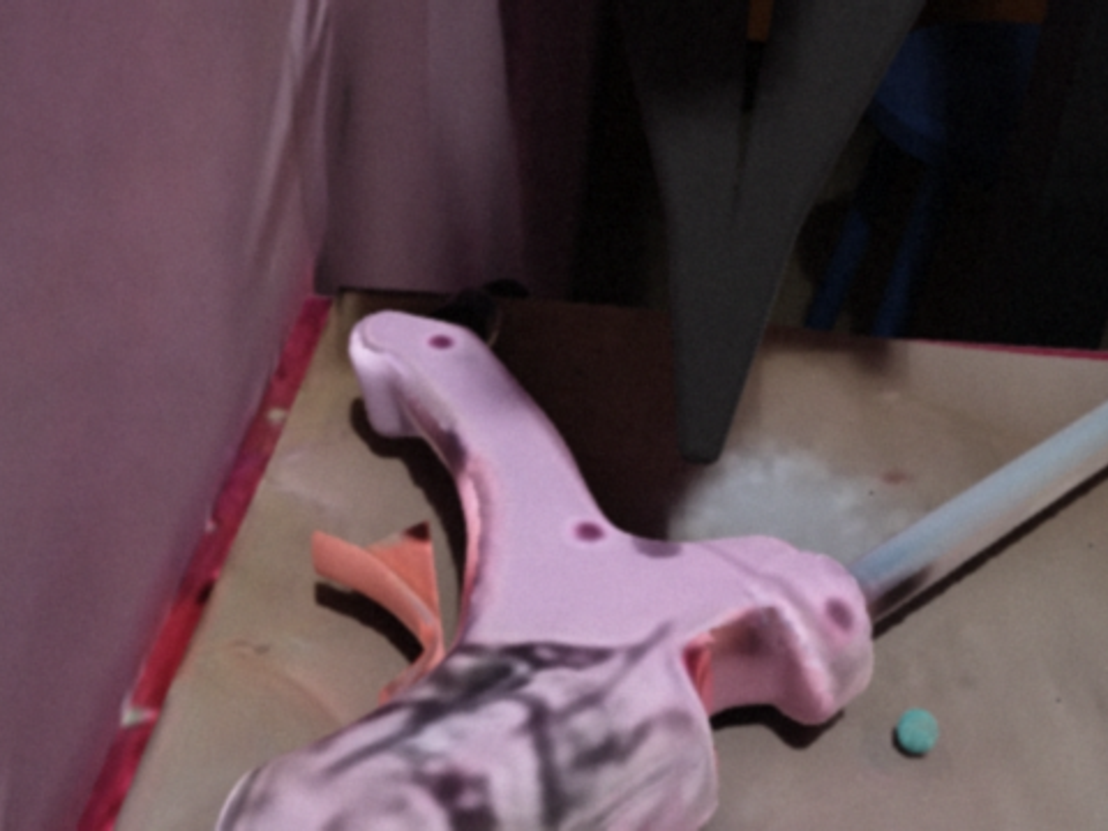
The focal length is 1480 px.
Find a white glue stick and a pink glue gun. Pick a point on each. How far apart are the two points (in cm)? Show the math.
White glue stick: at (963, 534), depth ≈ 24.2 cm
Pink glue gun: at (485, 725), depth ≈ 18.9 cm
Offset in the image plane ≈ 7.6 cm
Depth offset = 24.2 − 18.9 = 5.3 cm
Total distance = √(offset in the image plane² + depth offset²) = √(7.6² + 5.3²) = 9.3 cm
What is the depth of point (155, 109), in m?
0.22
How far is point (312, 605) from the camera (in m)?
0.24
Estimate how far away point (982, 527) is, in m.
0.24
